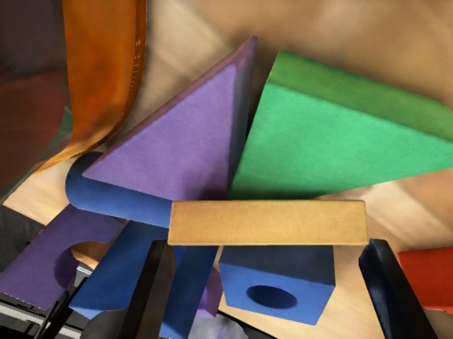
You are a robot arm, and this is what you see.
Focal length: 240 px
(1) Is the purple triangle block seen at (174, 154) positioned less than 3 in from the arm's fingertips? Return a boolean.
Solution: true
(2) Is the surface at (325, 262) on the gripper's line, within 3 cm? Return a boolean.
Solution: false
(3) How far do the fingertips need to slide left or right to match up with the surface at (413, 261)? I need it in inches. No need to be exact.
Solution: right 4 in
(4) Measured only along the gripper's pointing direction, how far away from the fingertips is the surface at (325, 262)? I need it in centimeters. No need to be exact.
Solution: 1 cm
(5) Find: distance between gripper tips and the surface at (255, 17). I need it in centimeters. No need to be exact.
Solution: 9 cm
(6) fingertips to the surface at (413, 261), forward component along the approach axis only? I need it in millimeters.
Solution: 10 mm
